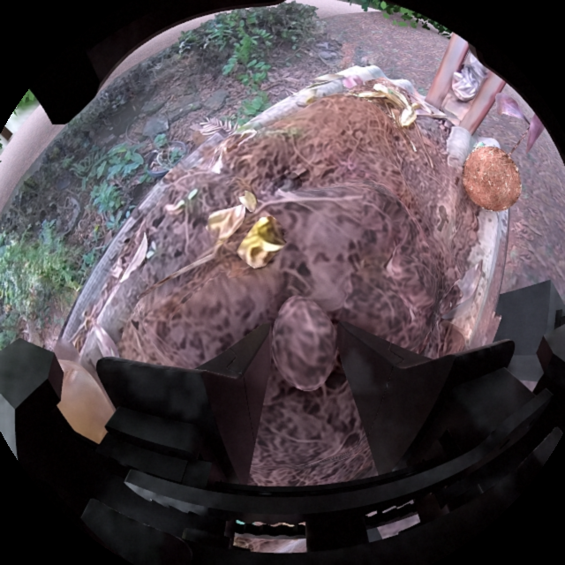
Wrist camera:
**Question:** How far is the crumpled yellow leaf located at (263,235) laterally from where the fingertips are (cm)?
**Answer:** 2.4 cm to the left

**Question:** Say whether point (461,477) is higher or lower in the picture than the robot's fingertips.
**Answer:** lower

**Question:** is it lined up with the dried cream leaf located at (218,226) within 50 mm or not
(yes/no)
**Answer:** no

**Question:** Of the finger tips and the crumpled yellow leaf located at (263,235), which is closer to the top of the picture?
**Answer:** the crumpled yellow leaf located at (263,235)

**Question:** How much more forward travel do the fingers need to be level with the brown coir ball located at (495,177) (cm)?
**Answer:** 6.5 cm

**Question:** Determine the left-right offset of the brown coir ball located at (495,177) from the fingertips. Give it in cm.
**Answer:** 21.6 cm to the right

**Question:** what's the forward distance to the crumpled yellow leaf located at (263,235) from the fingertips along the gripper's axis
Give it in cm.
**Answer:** 5.5 cm

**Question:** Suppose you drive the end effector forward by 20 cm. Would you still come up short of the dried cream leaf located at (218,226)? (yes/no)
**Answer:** no

